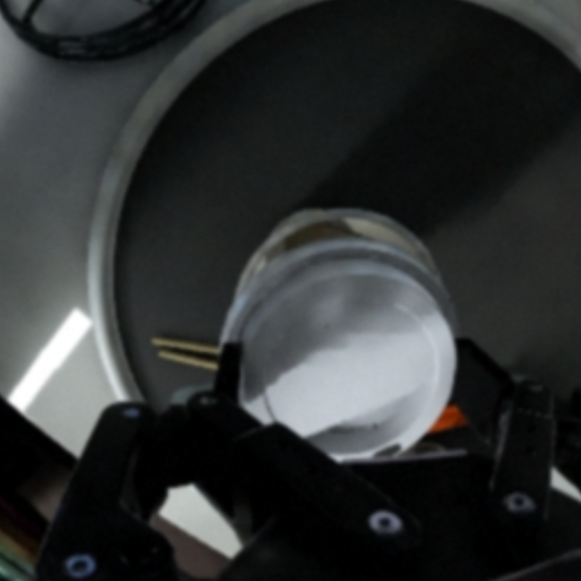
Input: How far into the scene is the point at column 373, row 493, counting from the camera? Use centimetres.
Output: 7.6
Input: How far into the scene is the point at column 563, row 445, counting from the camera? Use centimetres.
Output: 11.5
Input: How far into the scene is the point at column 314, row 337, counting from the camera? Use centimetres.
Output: 15.0
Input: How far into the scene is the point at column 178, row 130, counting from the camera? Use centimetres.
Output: 27.2
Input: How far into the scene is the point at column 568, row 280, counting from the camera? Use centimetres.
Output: 31.9
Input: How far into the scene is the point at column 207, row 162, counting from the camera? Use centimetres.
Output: 27.9
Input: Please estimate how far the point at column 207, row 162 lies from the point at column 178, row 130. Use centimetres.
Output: 2.7
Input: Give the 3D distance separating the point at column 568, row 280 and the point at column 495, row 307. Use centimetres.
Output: 6.8
